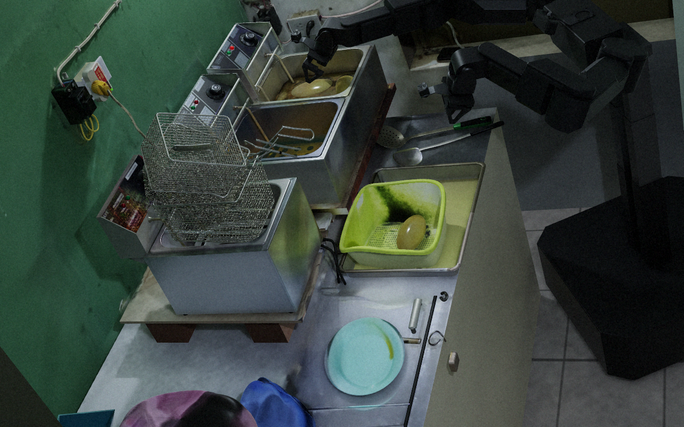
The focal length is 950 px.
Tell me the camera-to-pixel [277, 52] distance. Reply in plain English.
The range from the camera to pixel [277, 52] is 3.04 m.
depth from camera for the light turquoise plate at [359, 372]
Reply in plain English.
The camera is separated from the light turquoise plate at [359, 372] by 2.31 m.
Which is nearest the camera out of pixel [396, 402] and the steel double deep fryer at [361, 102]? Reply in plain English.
Between pixel [396, 402] and the steel double deep fryer at [361, 102], the one closer to the camera is pixel [396, 402].
